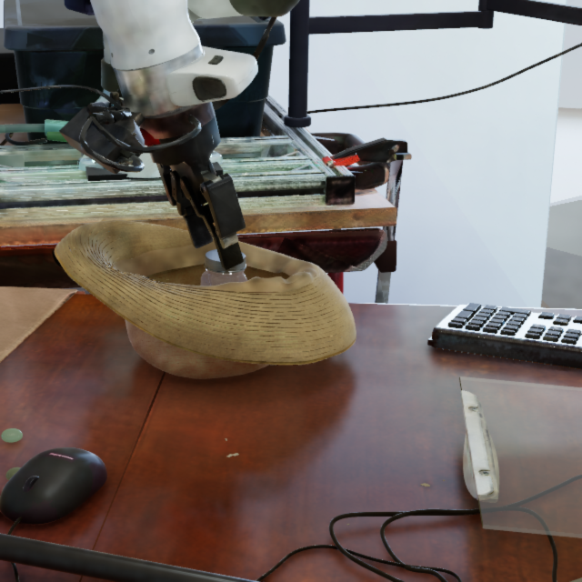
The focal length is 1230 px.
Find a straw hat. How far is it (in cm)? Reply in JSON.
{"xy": [300, 293], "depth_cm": 122.0}
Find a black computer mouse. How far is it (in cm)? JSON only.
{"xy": [68, 475], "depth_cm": 98.9}
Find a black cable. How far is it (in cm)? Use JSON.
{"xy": [416, 512], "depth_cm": 98.0}
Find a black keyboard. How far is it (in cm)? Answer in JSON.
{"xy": [555, 345], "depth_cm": 128.2}
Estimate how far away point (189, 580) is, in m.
0.863
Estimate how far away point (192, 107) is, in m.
1.169
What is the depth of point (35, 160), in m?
1.710
